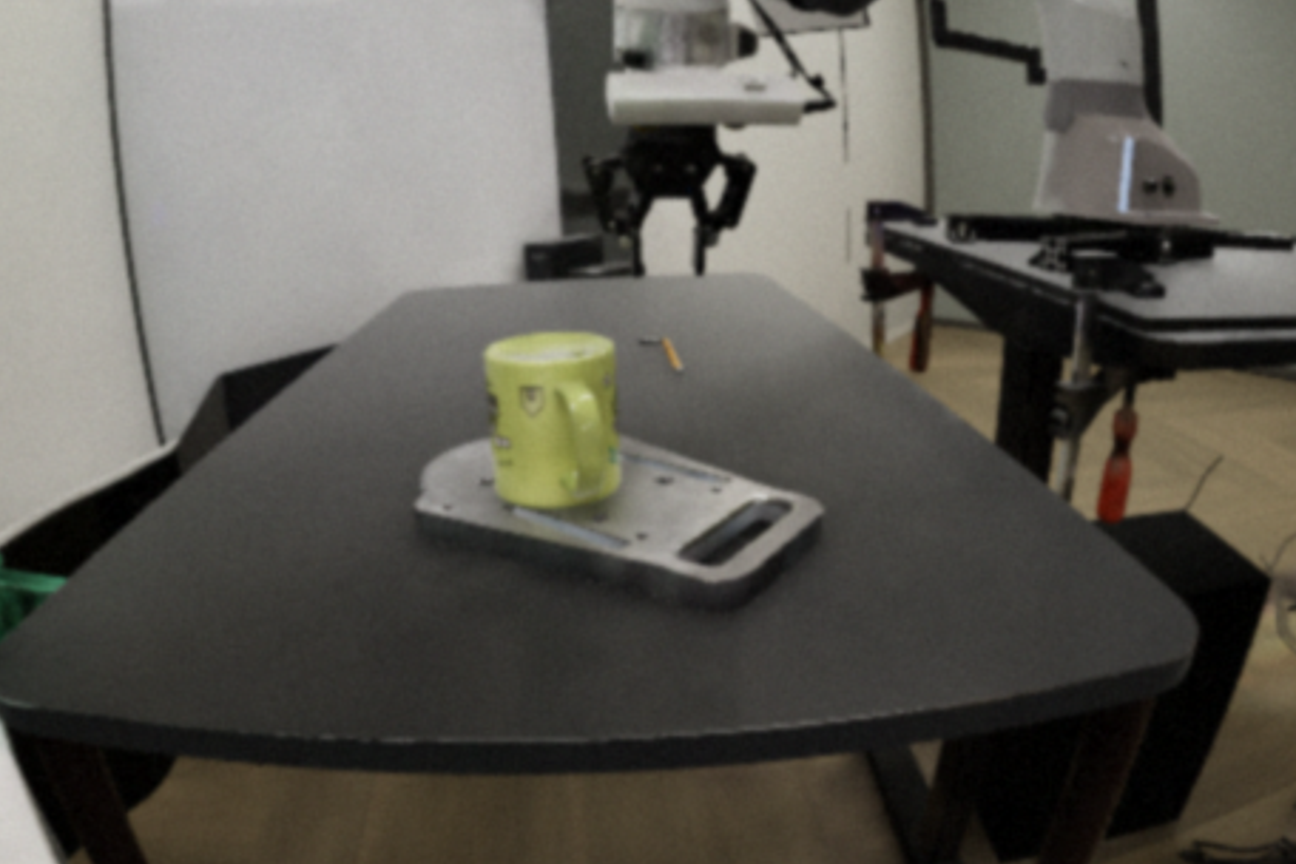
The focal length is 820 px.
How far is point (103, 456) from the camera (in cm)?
141.8
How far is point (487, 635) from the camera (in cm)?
41.5
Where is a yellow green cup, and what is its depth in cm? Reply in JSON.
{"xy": [535, 447], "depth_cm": 50.3}
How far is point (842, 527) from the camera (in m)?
0.501
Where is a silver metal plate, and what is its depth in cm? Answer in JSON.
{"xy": [655, 490], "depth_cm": 53.1}
